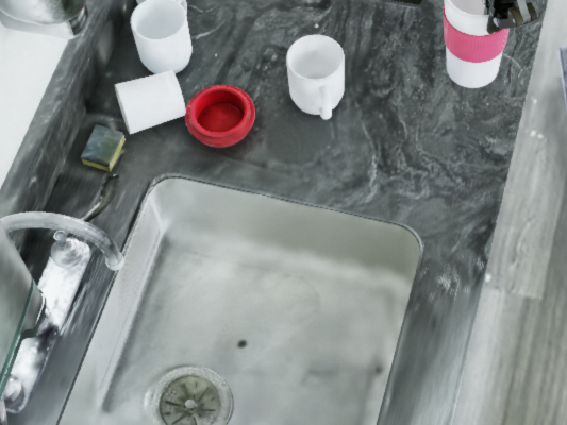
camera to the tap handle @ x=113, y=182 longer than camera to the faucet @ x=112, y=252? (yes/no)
Yes
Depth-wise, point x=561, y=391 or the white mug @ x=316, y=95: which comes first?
The white mug @ x=316, y=95
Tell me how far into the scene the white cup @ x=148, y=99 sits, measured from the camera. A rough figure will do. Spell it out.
One hundred sixty-four centimetres
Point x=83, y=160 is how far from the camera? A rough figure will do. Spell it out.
One hundred sixty-six centimetres
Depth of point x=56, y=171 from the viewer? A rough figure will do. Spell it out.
One hundred sixty-five centimetres
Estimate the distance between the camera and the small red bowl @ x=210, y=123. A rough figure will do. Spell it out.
One hundred sixty-eight centimetres
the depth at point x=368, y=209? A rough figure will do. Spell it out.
One hundred sixty-one centimetres
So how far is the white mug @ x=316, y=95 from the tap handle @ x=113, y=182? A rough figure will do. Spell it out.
Thirty-one centimetres
